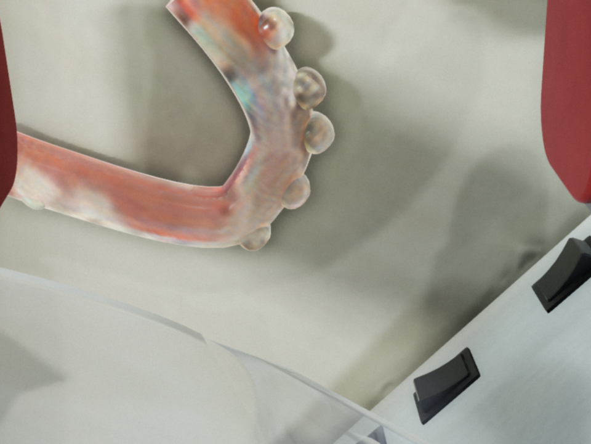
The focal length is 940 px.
Operator: depth of point x=502, y=296
Answer in cm. Reply in plain English.
Robot: The range from the camera to point x=502, y=296 is 19.4 centimeters.
Operator: How far is it from the pink denture near x=203, y=213 over to point x=267, y=69? Answer in cm. Reply in plain English.
Robot: The vector from the pink denture near x=203, y=213 to point x=267, y=69 has a length of 3.1 centimeters.
Operator: How much distance lies between point x=502, y=296 and point x=4, y=77, point to point? Answer in cm. Reply in plain English.
Robot: Going straight from point x=502, y=296 to point x=4, y=77 covers 11.0 centimeters.
Operator: Checking: how far is the pink denture near x=203, y=213 from my camera right now? Answer in cm. Reply in plain English.
Robot: Measured from the camera, the pink denture near x=203, y=213 is 18.1 centimeters away.
Operator: What's the depth of point x=141, y=178 in this frame? Answer in cm. Reply in plain English.
Robot: The distance between the lens and point x=141, y=178 is 18.2 centimeters.
